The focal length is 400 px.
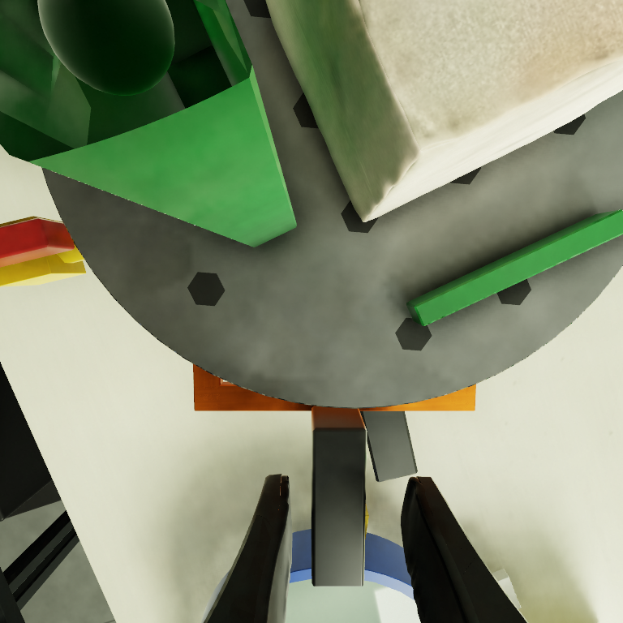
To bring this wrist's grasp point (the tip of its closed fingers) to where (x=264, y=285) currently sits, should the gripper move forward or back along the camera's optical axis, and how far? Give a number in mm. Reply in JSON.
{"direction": "back", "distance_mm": 39}

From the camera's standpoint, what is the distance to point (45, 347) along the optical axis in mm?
197

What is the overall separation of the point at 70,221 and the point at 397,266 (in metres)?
0.060

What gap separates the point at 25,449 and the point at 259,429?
45.6 centimetres

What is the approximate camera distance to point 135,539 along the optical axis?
208mm

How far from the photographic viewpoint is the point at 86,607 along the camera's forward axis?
1.023 m

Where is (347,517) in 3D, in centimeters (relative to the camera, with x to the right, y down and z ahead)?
(0.9, 5.3, 10.3)

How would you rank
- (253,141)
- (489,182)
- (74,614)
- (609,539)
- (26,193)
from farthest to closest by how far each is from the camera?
(74,614) > (609,539) > (26,193) > (489,182) > (253,141)

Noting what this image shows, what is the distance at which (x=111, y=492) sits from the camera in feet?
0.673

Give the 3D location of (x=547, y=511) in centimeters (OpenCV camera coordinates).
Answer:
(12.3, 10.4, 20.8)

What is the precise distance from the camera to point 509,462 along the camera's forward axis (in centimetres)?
20.5

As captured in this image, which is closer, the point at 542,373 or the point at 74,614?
the point at 542,373

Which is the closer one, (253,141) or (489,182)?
(253,141)

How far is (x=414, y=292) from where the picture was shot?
7.3 cm

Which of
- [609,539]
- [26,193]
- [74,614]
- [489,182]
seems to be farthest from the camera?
[74,614]

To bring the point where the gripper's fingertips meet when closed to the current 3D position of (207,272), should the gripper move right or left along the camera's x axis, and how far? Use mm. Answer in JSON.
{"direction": "left", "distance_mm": 29}

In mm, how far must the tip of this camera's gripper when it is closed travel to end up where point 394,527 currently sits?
119

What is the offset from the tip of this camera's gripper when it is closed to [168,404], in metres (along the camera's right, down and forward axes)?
(-0.082, -0.004, 0.089)

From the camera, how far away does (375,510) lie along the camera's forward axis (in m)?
0.207

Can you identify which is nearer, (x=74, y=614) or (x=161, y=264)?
(x=161, y=264)

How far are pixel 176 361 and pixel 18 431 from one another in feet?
1.435

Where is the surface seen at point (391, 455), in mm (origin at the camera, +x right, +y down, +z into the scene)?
(30, 53, 147)

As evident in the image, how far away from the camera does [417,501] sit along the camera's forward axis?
9.8 centimetres

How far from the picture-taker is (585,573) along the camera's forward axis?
0.212m

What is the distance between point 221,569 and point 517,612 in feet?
0.591

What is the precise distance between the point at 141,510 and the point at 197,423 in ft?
0.182

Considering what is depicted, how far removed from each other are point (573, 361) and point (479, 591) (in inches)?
6.35
